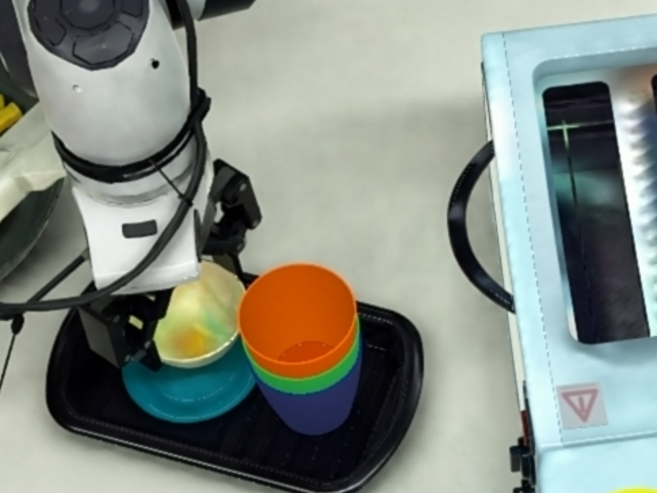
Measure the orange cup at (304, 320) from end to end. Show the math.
Physical span ≈ 7.9 cm
Edges: (237, 320), (355, 320)
Apparent span = 355 - 237 = 118 px
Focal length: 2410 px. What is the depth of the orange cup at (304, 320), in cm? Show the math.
Distance = focal length × physical span / apparent span = 2410 × 7.9 / 118 = 161.3 cm
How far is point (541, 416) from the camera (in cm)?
143.3
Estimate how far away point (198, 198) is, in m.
1.47
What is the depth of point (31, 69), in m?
1.38
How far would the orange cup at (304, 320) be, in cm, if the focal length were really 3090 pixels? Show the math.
Distance = focal length × physical span / apparent span = 3090 × 7.9 / 118 = 206.9 cm
